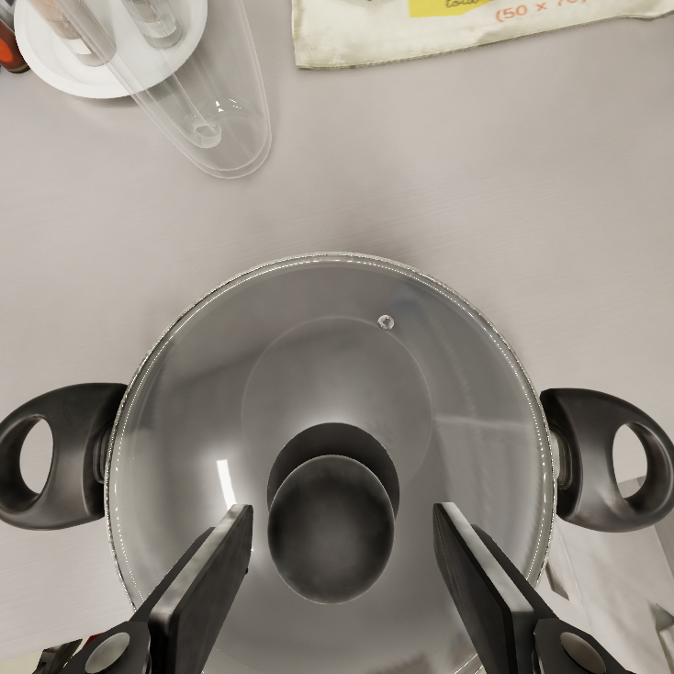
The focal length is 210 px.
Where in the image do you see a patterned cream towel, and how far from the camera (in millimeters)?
[332, 23], 261 millimeters

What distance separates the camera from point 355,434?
98 millimetres

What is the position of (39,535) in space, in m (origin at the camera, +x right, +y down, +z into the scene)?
(-0.297, 0.198, 0.227)

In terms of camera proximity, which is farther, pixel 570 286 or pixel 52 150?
pixel 52 150

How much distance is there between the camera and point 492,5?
0.258 metres

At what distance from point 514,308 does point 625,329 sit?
0.412 ft

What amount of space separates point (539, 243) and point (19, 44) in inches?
25.36

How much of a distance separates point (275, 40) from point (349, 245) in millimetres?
289

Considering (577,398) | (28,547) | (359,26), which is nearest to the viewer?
(577,398)

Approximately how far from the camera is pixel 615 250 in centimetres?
23.7

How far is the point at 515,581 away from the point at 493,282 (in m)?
0.259

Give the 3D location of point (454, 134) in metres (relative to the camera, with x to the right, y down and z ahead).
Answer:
(0.146, -0.250, 0.252)

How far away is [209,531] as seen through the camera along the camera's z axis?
0.240ft

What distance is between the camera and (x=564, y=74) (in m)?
0.256

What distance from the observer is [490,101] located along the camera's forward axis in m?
0.255

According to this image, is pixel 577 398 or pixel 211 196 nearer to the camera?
pixel 577 398

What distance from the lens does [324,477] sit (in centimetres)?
7.5

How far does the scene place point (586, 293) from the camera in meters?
0.234
